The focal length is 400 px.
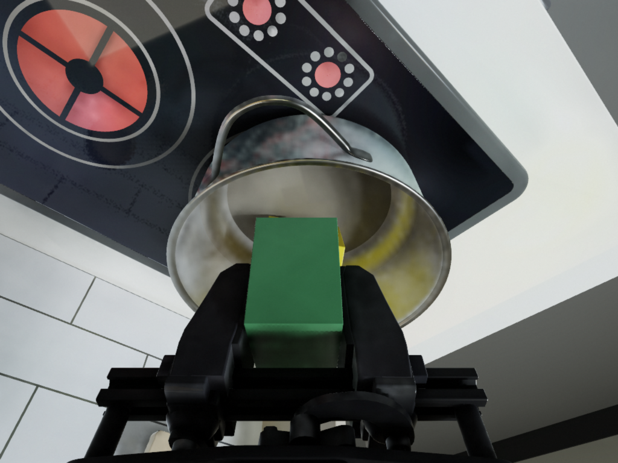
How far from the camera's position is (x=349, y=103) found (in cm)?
17.5

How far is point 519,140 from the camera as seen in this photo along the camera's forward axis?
0.630 feet

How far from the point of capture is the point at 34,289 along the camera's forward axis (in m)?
0.23

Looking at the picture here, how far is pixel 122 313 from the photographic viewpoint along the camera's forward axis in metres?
0.26

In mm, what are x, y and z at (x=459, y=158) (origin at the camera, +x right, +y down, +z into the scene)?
(73, -36, 194)

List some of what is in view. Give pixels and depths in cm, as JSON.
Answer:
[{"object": "green block", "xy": [305, 289], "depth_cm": 11.1}]

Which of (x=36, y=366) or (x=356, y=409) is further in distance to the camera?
(x=36, y=366)

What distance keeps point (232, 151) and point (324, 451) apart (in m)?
0.12

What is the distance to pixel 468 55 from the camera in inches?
6.50

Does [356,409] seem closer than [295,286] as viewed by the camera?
Yes

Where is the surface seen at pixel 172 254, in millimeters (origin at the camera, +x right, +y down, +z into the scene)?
(-56, 10, 165)

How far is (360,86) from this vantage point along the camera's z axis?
0.17 metres

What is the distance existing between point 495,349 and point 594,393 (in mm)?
585

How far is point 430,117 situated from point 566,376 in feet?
5.53

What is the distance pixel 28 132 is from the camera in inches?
7.28

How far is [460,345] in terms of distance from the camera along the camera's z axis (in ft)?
1.03

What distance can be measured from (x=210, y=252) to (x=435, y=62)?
0.459 feet

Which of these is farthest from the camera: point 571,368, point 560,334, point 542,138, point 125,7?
point 571,368
